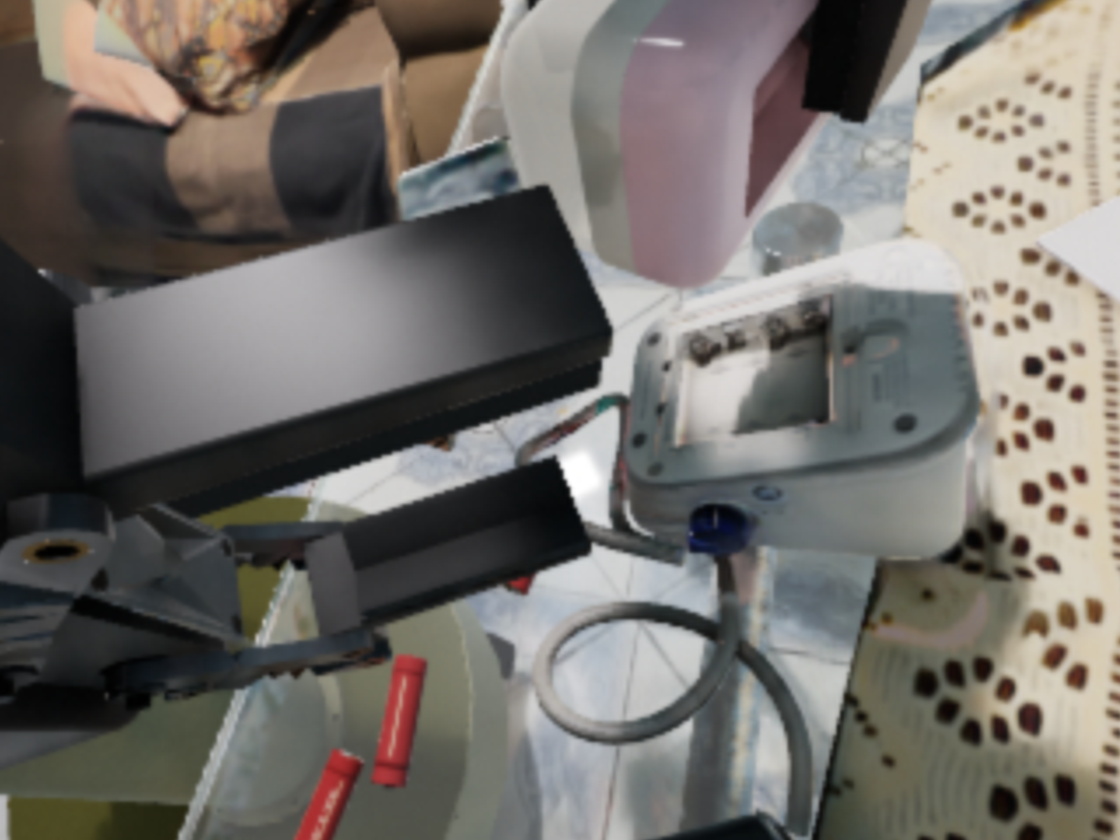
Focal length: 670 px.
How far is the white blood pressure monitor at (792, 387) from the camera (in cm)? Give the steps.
Physical size: about 12.0 cm
Endpoints: (633, 372), (979, 406)
Size in pixels = sqrt((979 - 633)^2 + (406 - 372)^2) = 348 px
Depth = focal length * physical size / size in pixels = 670 * 12.0 / 348 = 23.1 cm
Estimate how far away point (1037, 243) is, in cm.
29.4
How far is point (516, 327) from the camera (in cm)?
7.2
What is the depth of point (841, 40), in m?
0.119
